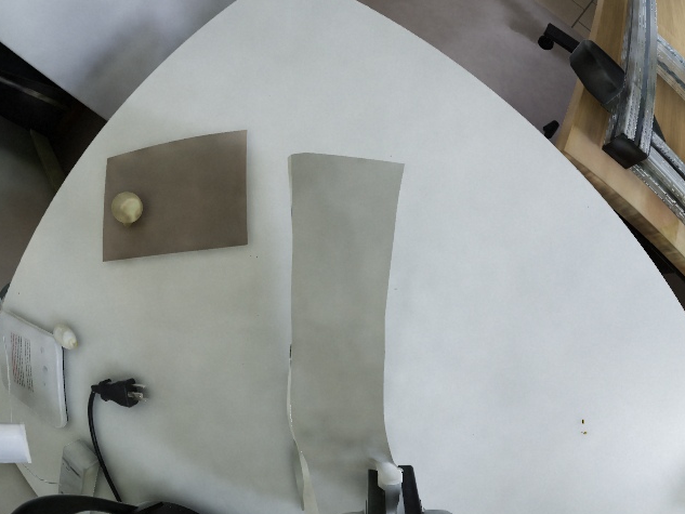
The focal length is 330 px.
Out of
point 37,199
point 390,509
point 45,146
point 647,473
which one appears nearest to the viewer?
point 390,509

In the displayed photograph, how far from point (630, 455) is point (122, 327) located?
544mm

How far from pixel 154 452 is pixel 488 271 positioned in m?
0.356

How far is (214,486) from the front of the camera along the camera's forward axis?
0.809 ft

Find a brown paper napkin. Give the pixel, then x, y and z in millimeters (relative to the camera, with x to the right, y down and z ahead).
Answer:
[197, 199], at (-128, -50, 271)

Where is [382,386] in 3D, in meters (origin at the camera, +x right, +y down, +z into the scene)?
(0.012, 0.042, 0.100)

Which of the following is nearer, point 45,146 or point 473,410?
point 473,410

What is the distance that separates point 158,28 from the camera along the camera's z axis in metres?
0.703

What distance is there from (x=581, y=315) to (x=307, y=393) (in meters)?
0.254

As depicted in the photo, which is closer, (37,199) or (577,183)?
(577,183)

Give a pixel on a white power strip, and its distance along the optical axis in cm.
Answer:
[80,482], 22.4 cm

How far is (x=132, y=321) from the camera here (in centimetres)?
26.7

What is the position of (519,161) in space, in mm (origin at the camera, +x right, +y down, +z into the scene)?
(157, -85, 257)

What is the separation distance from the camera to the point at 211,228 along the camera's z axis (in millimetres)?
267

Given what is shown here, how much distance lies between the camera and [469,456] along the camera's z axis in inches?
9.26

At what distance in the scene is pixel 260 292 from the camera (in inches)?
10.29

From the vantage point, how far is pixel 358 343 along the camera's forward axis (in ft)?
0.355

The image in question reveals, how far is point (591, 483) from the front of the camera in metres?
0.218

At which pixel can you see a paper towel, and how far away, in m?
(333, 197), 0.119 m

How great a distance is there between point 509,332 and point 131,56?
109.3 cm
